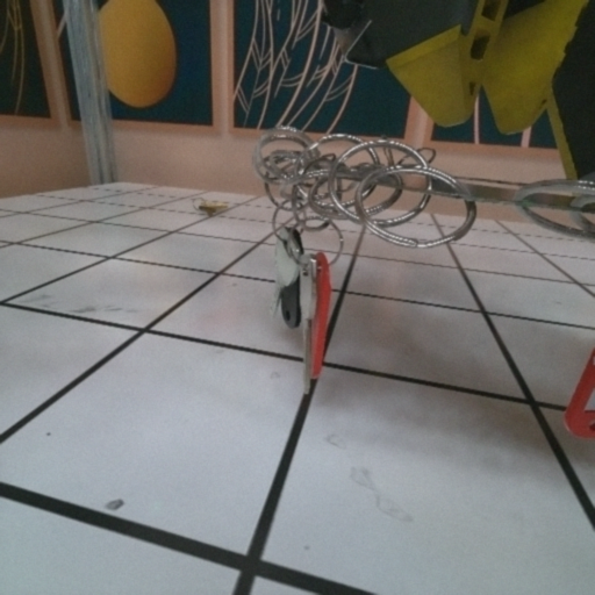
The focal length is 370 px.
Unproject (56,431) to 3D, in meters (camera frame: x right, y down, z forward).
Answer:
(-0.089, 0.049, 0.136)

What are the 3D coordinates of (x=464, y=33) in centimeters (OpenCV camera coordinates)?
(6.1, -9.7, 13.6)

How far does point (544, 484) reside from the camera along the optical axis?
0.13 metres

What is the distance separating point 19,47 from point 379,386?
2.485 ft

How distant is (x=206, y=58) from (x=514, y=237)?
587 millimetres

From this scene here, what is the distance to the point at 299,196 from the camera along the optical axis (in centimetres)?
11.7

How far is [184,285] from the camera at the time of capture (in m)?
0.27

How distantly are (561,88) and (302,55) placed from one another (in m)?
0.61

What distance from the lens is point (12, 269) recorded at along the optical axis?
0.28 metres

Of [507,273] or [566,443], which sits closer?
[566,443]

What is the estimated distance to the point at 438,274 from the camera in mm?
328

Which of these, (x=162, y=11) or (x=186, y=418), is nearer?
(x=186, y=418)

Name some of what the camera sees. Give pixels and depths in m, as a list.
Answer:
- split ring [298,220]: 0.117 m
- key [309,280]: 0.128 m

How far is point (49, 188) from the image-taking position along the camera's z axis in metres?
0.66

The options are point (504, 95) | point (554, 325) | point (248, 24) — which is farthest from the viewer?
point (248, 24)

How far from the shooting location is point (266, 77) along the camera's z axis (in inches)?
25.16

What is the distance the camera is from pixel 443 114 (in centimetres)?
16.5

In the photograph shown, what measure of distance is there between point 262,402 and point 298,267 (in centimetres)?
6.0
